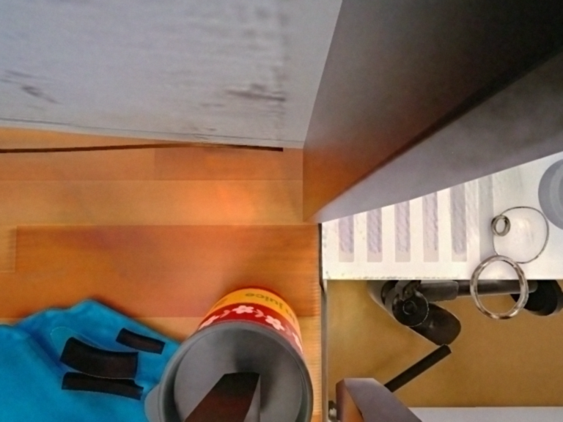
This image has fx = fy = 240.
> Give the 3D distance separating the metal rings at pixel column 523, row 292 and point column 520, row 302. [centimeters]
0.7
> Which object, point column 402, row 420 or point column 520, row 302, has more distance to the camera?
point column 520, row 302
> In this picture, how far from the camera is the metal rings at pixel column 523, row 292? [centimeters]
15.3
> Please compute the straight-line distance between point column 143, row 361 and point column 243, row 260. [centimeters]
8.3
